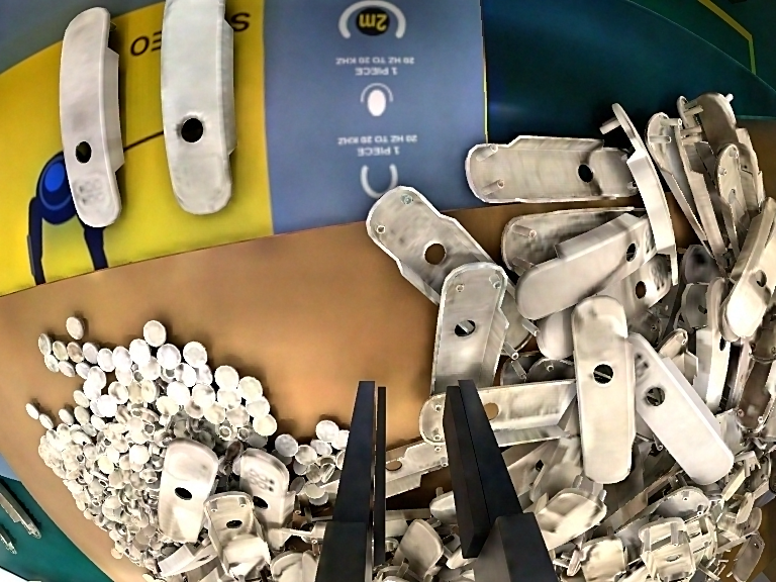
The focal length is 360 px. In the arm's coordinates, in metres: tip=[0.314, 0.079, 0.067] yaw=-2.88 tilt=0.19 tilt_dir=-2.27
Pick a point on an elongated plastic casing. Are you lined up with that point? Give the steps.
Elongated plastic casing: pixel (613, 454)
Where the gripper would land: (384, 319)
Gap right in the picture ≈ 0.097 m
Gap up in the picture ≈ -0.053 m
Picture right, in the arm's axes = (cos(yaw), sin(yaw)) = (cos(-2.88), sin(-2.88)) = (-0.966, -0.259)
Picture up, in the arm's axes = (-sin(yaw), cos(yaw)) = (0.259, -0.966)
Move = gap right · picture right + gap up · picture up = 0.097 · (-0.966, -0.259) + (-0.053) · (0.259, -0.966) = (-0.107, 0.026) m
New position = tip + move = (0.314, 0.079) + (-0.107, 0.026) = (0.207, 0.105) m
Distance to move = √((-0.107)² + 0.026²) = 0.110 m
Lined up (within 0.02 m)? 0.110 ≥ 0.02, so no
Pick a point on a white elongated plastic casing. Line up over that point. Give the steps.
White elongated plastic casing: pixel (197, 167)
Where the gripper would land: (384, 319)
Gap right in the picture ≈ -0.068 m
Gap up in the picture ≈ 0.065 m
Picture right, in the arm's axes = (cos(yaw), sin(yaw)) = (cos(-2.88), sin(-2.88)) = (-0.966, -0.259)
Picture up, in the arm's axes = (-sin(yaw), cos(yaw)) = (0.259, -0.966)
Move = gap right · picture right + gap up · picture up = -0.068 · (-0.966, -0.259) + 0.065 · (0.259, -0.966) = (0.083, -0.045) m
New position = tip + move = (0.314, 0.079) + (0.083, -0.045) = (0.397, 0.034) m
Distance to move = √(0.083² + (-0.045)²) = 0.094 m
Lined up already (within 0.02 m)? 0.094 ≥ 0.02, so no
